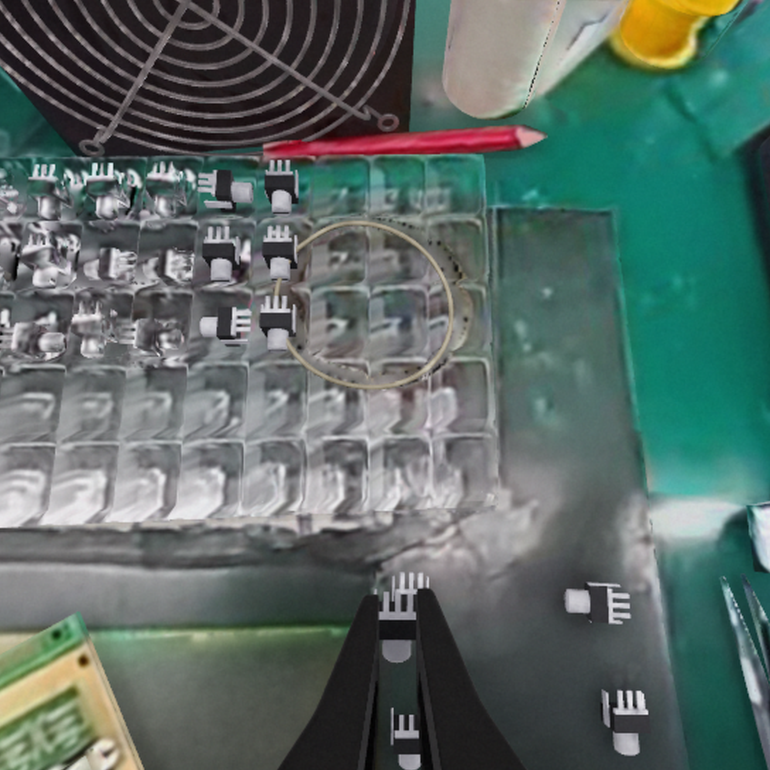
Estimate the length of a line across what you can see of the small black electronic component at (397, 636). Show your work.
Real span: about 1.6 cm
Opposite edges: (397, 591), (397, 662)
Apparent span = 662 - 591 = 71 px
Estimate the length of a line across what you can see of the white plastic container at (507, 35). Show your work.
Real span: about 3.5 cm
Opposite edges: (447, 28), (553, 41)
Apparent span = sqrt((553 - 447)^2 + (41 - 28)^2) = 107 px
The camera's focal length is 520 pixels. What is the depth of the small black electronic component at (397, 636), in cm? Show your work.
Depth = focal length * real span / apparent span = 520 * 1.6 / 71 = 11.7 cm
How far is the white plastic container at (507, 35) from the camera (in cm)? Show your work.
Depth = focal length * real span / apparent span = 520 * 3.5 / 107 = 17.0 cm
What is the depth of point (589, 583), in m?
0.151
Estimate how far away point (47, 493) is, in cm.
15.9
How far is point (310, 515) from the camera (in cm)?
16.1
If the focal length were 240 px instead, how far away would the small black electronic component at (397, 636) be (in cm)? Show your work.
Depth = focal length * real span / apparent span = 240 * 1.6 / 71 = 5.4 cm
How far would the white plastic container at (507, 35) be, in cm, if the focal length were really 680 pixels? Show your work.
Depth = focal length * real span / apparent span = 680 * 3.5 / 107 = 22.2 cm
